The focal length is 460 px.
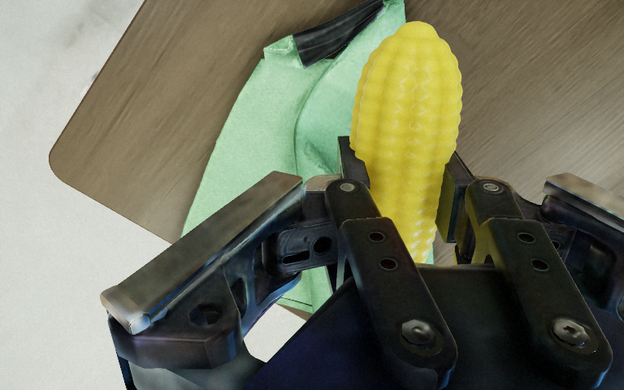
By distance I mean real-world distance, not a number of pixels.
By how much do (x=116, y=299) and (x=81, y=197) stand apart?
3.769ft

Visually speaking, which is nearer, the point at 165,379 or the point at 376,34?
the point at 165,379

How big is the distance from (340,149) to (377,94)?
0.025 metres

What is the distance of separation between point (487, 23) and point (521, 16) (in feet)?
0.060

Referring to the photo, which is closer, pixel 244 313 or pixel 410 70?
pixel 244 313

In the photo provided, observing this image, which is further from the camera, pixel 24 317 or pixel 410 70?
pixel 24 317

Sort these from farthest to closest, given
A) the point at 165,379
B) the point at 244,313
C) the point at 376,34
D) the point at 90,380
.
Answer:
the point at 90,380 > the point at 376,34 > the point at 244,313 > the point at 165,379

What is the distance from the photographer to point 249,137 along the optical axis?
0.901 feet

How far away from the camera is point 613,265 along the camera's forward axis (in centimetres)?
11.8

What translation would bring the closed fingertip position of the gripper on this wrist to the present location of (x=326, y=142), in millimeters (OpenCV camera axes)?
(-20, -17, 101)

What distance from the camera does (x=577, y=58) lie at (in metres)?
0.262

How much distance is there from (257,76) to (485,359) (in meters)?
0.208

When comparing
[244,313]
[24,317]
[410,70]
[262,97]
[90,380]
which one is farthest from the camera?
[90,380]

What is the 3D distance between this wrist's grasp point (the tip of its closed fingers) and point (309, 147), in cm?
10.3

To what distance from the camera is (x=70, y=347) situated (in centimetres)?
137.4

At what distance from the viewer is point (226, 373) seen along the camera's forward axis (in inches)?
3.22

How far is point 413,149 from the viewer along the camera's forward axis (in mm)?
138

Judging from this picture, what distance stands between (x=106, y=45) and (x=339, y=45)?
2.736 ft

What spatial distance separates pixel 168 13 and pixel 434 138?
170mm

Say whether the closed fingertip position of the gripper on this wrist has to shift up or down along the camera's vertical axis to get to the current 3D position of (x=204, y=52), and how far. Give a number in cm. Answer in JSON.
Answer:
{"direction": "up", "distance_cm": 6.4}

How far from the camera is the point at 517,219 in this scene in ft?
0.344

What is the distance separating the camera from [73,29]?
905 mm

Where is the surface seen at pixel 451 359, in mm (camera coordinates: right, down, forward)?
(21, 25, 70)

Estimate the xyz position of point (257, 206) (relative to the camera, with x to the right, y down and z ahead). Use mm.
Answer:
(-13, 3, 108)

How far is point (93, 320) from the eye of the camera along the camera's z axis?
1320 mm

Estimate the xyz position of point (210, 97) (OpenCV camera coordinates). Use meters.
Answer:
(-0.058, -0.056, 0.265)

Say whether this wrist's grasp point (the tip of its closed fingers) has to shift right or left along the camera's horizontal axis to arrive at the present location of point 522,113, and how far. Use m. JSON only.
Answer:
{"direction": "right", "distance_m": 0.098}
